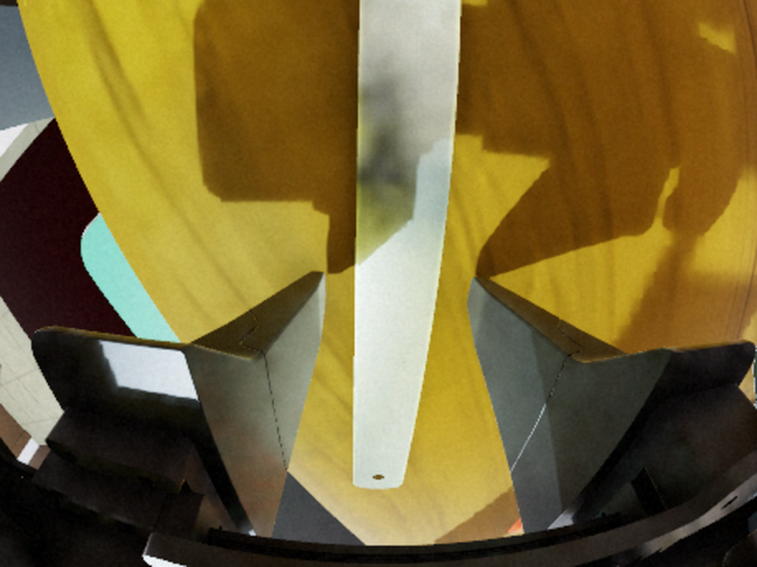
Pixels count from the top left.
From the end effector fingertips to the surface at (x=30, y=70) it is 10 inches.
Distance from the claw tips to the surface at (x=381, y=447) is estimated at 3 inches.
Relative to the end effector, the surface at (x=421, y=358) falls on the right.
The gripper, to aim squarely at the surface at (x=421, y=358), must move in the image down.
